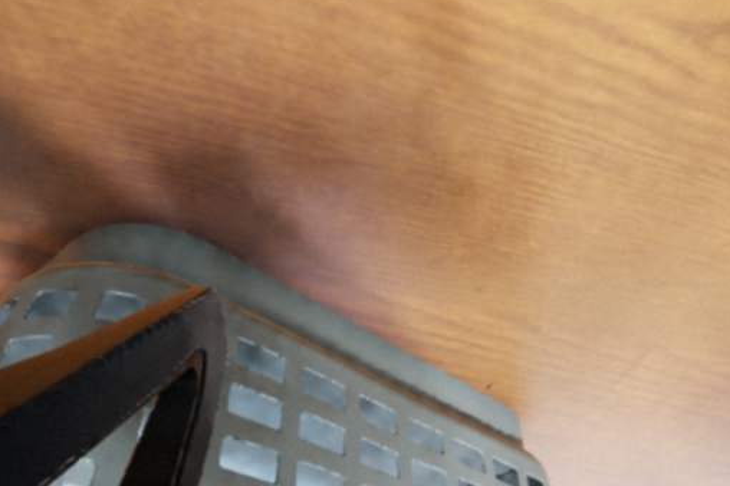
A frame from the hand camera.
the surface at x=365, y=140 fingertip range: 0.156 m.
